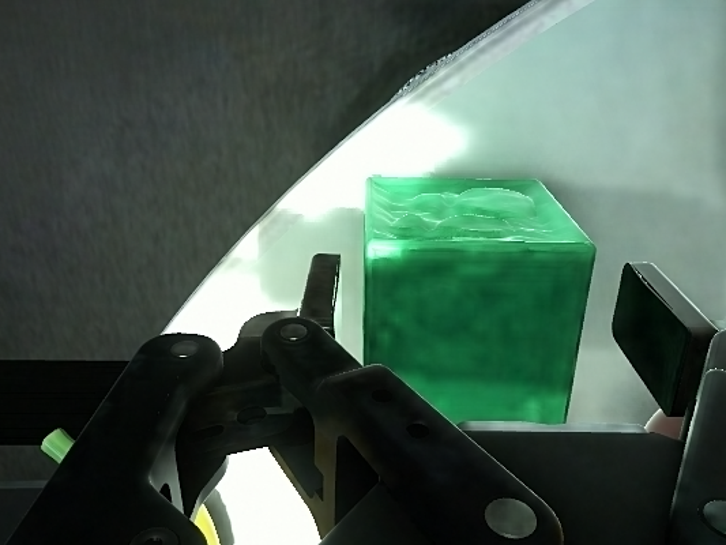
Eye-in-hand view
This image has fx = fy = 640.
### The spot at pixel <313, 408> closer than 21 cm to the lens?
Yes

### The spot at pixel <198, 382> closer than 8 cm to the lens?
No

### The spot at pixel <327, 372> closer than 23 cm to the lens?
Yes

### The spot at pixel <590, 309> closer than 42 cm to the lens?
Yes

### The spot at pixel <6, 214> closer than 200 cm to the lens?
Yes

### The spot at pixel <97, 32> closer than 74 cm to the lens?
No

